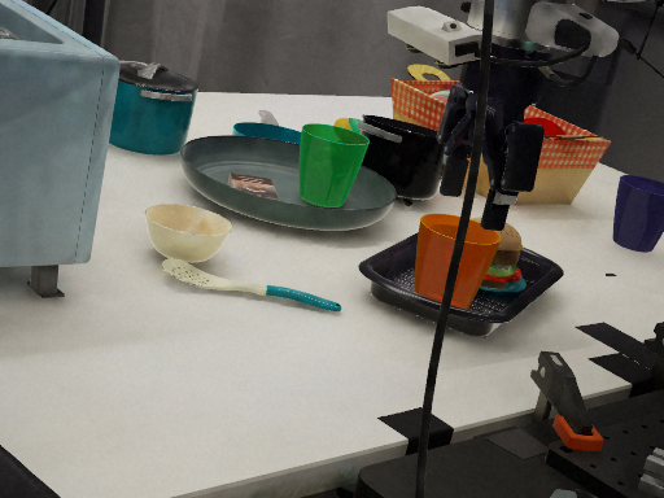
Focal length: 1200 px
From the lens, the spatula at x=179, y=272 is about 42 in away.
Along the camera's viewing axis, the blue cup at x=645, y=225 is 58 in out.
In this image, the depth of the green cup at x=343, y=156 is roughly 52 in.
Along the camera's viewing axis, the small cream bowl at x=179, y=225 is 46 in out.
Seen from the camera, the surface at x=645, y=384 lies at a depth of 43 in.
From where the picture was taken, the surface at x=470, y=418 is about 37 in away.
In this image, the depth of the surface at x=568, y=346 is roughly 45 in.
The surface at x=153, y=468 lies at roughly 30 in from the camera.
